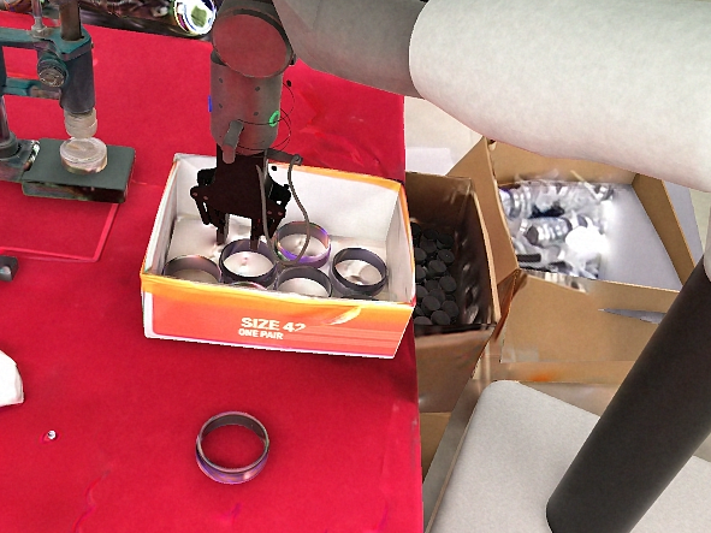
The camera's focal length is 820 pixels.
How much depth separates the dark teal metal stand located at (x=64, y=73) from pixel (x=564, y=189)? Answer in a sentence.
Along the viewing axis, pixel (x=564, y=189) lies beyond the dark teal metal stand located at (x=64, y=73) by 1.07 m.
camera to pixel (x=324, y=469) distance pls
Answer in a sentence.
Seen from the camera, pixel (x=324, y=469) lies at a depth of 0.83 m.
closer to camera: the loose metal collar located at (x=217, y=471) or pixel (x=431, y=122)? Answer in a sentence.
The loose metal collar located at (x=217, y=471) and pixel (x=431, y=122) differ in depth, and the closer of them is the loose metal collar located at (x=217, y=471).
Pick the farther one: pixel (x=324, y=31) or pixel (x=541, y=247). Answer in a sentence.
Between pixel (x=541, y=247) and pixel (x=324, y=31), the one that lies farther from the camera is pixel (x=541, y=247).
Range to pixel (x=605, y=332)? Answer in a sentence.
The camera sees pixel (x=605, y=332) at a depth of 1.73 m.
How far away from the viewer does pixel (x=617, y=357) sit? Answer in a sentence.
Pixel (x=617, y=357) appears at a camera distance of 1.78 m.
